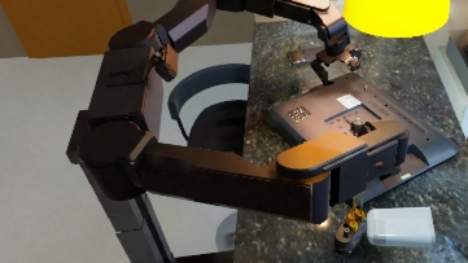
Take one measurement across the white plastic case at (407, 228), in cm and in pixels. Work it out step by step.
Physical size ≈ 14.2 cm
Endpoints: (367, 228), (434, 228)
Size in pixels = 434 - 367 = 67 px
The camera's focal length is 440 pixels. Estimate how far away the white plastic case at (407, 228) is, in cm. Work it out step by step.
Depth = focal length × physical size / size in pixels = 440 × 14.2 / 67 = 93.3 cm
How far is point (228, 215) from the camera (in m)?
2.387
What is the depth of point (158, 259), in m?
1.350
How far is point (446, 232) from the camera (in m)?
1.000
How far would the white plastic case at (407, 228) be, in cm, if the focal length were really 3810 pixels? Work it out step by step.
Depth = focal length × physical size / size in pixels = 3810 × 14.2 / 67 = 807.5 cm
